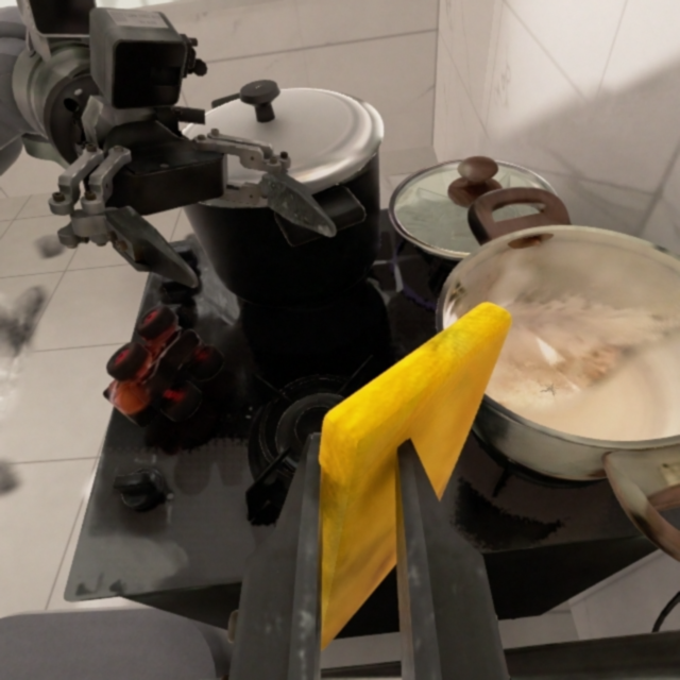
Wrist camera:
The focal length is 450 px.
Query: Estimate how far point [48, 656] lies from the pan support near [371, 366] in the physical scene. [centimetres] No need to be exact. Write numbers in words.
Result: Eighty-seven centimetres
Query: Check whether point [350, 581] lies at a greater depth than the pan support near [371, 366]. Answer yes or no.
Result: No
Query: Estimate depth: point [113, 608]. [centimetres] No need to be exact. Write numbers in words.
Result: Eighty-nine centimetres
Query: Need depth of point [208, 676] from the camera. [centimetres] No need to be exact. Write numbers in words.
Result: Seventy-nine centimetres
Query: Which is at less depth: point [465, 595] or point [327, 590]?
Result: Point [465, 595]
